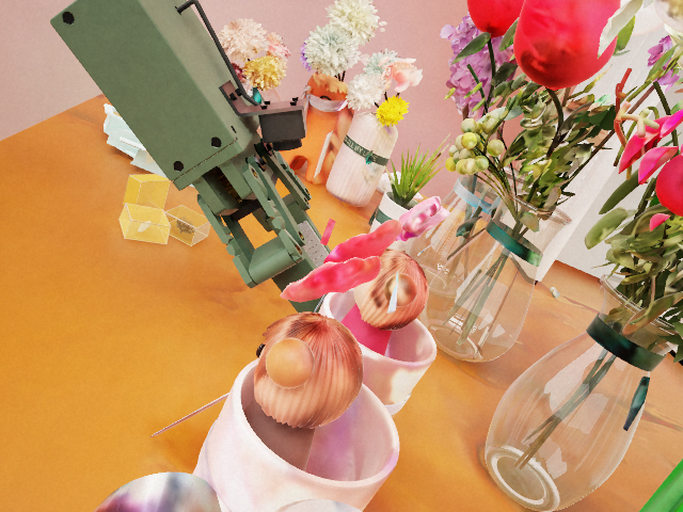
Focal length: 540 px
What distance separates the pink pot at 307,367 from the camera? A rough figure will do.
~7 inches
What depth does the camera see the pink ribbed vase at 361,148 at? A rough figure will do.
~26 inches
How much further away from here is the spot at 387,330 than the spot at 186,475? A rough figure will do.
~7 inches
Which is nearest the camera out of the spot at 536,4 and the white pot at 396,200?
the spot at 536,4
Let me know the depth of the spot at 15,203. A rough figure will do.
~15 inches
